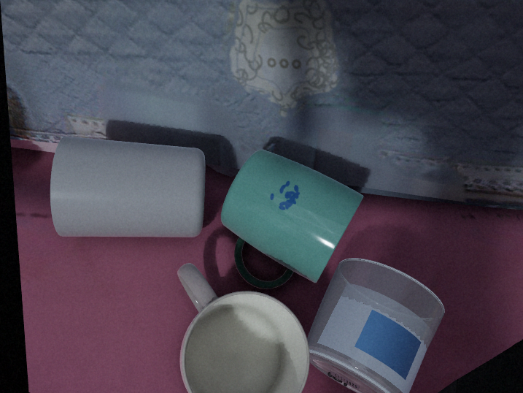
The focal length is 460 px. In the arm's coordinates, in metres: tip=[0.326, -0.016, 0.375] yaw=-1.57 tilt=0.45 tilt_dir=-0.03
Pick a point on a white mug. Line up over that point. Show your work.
White mug: at (232, 337)
Going straight down, the gripper lands at: (238, 373)
Error right in the picture ≈ -0.006 m
Error up in the picture ≈ 0.028 m
Picture right, in the arm's axes = (cos(yaw), sin(yaw)) = (cos(-1.57), sin(-1.57)) = (0.001, -1.000)
Picture up, in the arm's axes = (-sin(yaw), cos(yaw)) = (1.000, 0.001)
Move = error right · picture right + error up · picture up = -0.006 · (0.001, -1.000) + 0.028 · (1.000, 0.001) = (0.028, 0.006) m
Target = tip + move = (0.326, -0.016) + (0.028, 0.006) = (0.354, -0.010) m
Distance to move = √(0.028² + 0.006²) = 0.029 m
Lined up before the move (within 0.02 m)? 0.029 ≥ 0.02, so no
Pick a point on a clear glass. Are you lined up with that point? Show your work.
Clear glass: at (372, 318)
Going straight down, the gripper lands at: (238, 373)
Error right in the picture ≈ 0.095 m
Error up in the picture ≈ 0.037 m
Picture right, in the arm's axes = (cos(yaw), sin(yaw)) = (cos(-1.57), sin(-1.57)) = (0.001, -1.000)
Picture up, in the arm's axes = (-sin(yaw), cos(yaw)) = (1.000, 0.001)
Move = error right · picture right + error up · picture up = 0.095 · (0.001, -1.000) + 0.037 · (1.000, 0.001) = (0.037, -0.095) m
Target = tip + move = (0.326, -0.016) + (0.037, -0.095) = (0.363, -0.111) m
Distance to move = √(0.037² + (-0.095)²) = 0.102 m
Lined up (within 0.02 m)? 0.102 ≥ 0.02, so no
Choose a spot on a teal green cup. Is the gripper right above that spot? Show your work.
Teal green cup: at (297, 237)
Going straight down, the gripper lands at: (238, 373)
Error right in the picture ≈ 0.042 m
Error up in the picture ≈ 0.095 m
Picture right, in the arm's axes = (cos(yaw), sin(yaw)) = (cos(-1.57), sin(-1.57)) = (0.001, -1.000)
Picture up, in the arm's axes = (-sin(yaw), cos(yaw)) = (1.000, 0.001)
Move = error right · picture right + error up · picture up = 0.042 · (0.001, -1.000) + 0.095 · (1.000, 0.001) = (0.095, -0.042) m
Target = tip + move = (0.326, -0.016) + (0.095, -0.042) = (0.421, -0.058) m
Distance to move = √(0.095² + (-0.042)²) = 0.104 m
Lined up (within 0.02 m)? 0.104 ≥ 0.02, so no
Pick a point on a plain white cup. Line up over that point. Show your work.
Plain white cup: at (162, 182)
Going straight down, the gripper lands at: (238, 373)
Error right in the picture ≈ -0.059 m
Error up in the picture ≈ 0.136 m
Picture right, in the arm's axes = (cos(yaw), sin(yaw)) = (cos(-1.57), sin(-1.57)) = (0.001, -1.000)
Picture up, in the arm's axes = (-sin(yaw), cos(yaw)) = (1.000, 0.001)
Move = error right · picture right + error up · picture up = -0.059 · (0.001, -1.000) + 0.136 · (1.000, 0.001) = (0.136, 0.059) m
Target = tip + move = (0.326, -0.016) + (0.136, 0.059) = (0.462, 0.043) m
Distance to move = √(0.136² + 0.059²) = 0.148 m
Lined up before the move (within 0.02 m)? 0.148 ≥ 0.02, so no
